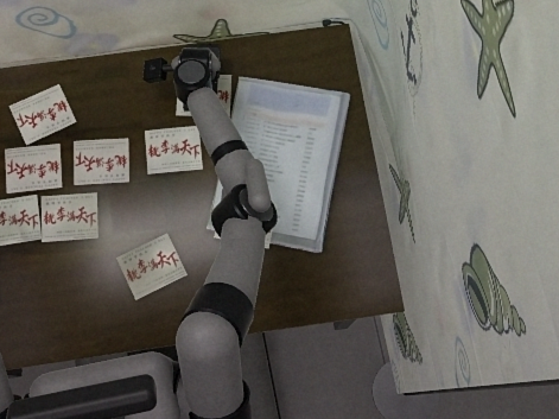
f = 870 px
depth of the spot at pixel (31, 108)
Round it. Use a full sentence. The spot at pixel (31, 108) is at a depth of 1.7 m.
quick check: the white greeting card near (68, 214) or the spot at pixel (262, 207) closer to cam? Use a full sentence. Comparing the white greeting card near (68, 214) with the spot at pixel (262, 207), the nearer to the camera is the spot at pixel (262, 207).
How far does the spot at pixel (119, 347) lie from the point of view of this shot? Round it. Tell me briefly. The depth of the spot at pixel (119, 347) is 1.6 m.
